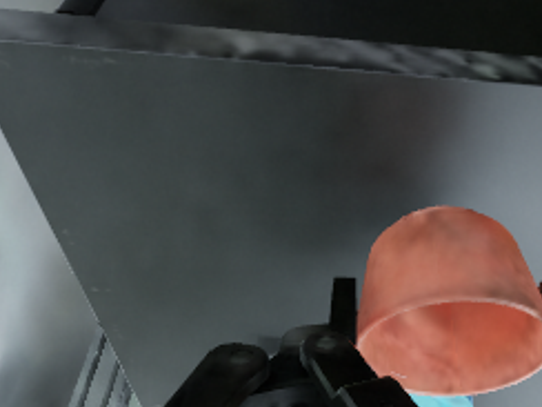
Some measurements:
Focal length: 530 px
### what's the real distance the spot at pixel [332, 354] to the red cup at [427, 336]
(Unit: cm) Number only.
7.7

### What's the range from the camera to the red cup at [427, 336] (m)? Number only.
0.176

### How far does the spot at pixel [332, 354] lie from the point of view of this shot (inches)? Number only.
4.4

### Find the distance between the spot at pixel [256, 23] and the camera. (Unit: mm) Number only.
190

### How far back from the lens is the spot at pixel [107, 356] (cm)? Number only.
66.7

